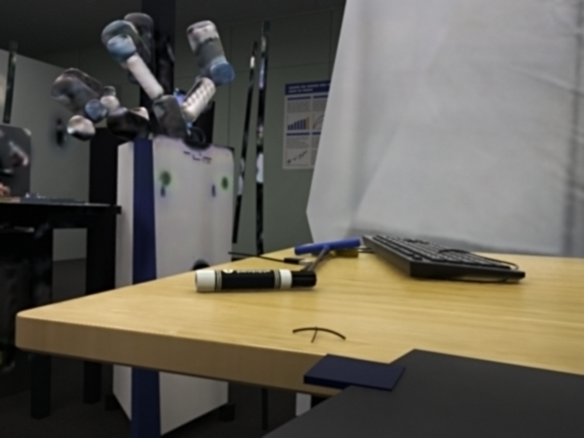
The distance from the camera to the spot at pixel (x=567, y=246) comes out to 120 cm.
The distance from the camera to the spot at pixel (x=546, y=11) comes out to 120 cm.
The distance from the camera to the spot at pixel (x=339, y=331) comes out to 32 cm.
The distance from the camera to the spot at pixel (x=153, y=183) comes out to 146 cm.
